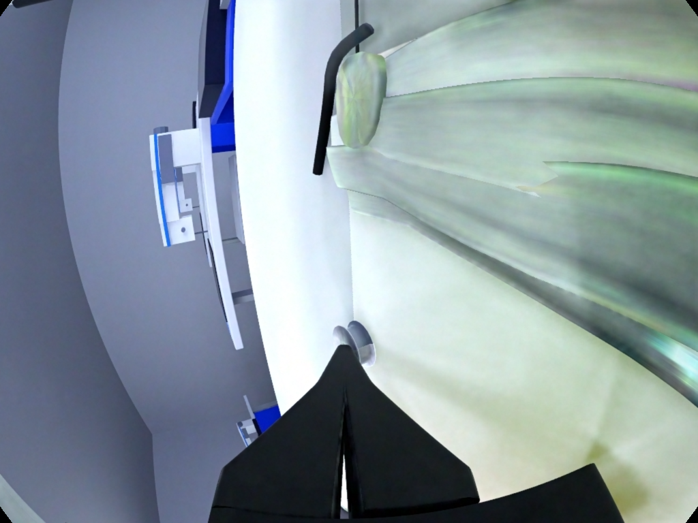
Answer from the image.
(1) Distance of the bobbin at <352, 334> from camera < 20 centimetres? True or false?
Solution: true
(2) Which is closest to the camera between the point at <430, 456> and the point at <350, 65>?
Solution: the point at <430, 456>
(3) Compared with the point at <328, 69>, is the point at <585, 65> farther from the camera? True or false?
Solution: false
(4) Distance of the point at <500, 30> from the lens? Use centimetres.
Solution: 2.9 centimetres
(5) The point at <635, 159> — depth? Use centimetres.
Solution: 1.9 centimetres
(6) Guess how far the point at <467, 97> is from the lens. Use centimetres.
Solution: 3.8 centimetres
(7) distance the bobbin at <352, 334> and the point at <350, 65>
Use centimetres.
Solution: 9.1 centimetres
